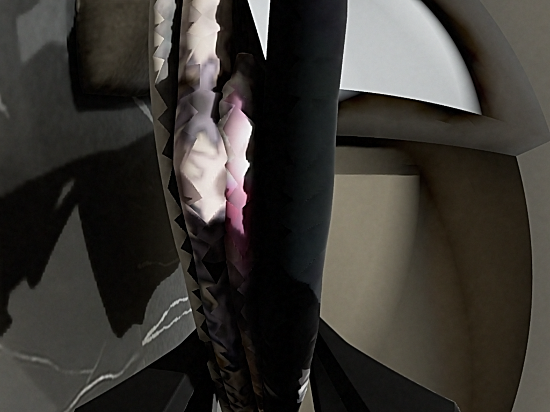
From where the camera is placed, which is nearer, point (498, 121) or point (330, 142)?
point (330, 142)

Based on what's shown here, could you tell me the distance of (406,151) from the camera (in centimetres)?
152.2

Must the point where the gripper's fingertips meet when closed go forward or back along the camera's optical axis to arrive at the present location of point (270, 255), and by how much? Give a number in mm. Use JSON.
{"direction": "back", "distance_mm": 56}

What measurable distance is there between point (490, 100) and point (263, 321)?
1.917 m

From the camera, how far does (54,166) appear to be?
104 millimetres

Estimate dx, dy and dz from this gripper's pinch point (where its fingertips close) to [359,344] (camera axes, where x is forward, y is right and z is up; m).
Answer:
(1.156, 0.495, -0.755)

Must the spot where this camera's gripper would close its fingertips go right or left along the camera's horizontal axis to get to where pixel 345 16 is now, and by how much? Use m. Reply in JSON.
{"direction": "right", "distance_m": 0.018}

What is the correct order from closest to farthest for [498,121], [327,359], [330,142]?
[330,142] → [327,359] → [498,121]

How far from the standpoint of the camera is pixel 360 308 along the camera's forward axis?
4.271 feet

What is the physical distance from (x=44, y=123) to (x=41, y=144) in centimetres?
1.2

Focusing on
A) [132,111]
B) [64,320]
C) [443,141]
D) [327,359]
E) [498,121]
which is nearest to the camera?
[327,359]

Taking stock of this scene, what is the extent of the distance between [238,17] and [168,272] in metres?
0.309

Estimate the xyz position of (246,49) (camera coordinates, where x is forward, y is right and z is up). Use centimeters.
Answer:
(6.1, -0.8, 4.4)

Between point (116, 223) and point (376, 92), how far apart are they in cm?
117.7

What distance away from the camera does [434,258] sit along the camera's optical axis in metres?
1.390

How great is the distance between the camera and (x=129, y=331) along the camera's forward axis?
17.7 centimetres

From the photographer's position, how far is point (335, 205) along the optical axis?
1409 mm

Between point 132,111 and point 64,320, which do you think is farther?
point 132,111

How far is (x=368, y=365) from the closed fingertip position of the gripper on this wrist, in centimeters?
5.8

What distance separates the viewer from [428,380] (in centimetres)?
121.9

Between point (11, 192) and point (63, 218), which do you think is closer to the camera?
point (11, 192)

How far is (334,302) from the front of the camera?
1.302m

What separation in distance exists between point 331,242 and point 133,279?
1.254 m

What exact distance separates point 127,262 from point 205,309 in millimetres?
174

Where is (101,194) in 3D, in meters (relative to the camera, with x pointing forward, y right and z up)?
(0.158, -0.130, 0.009)

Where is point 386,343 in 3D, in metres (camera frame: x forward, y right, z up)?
(1.266, 0.675, -0.832)

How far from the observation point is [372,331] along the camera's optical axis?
1.277 metres
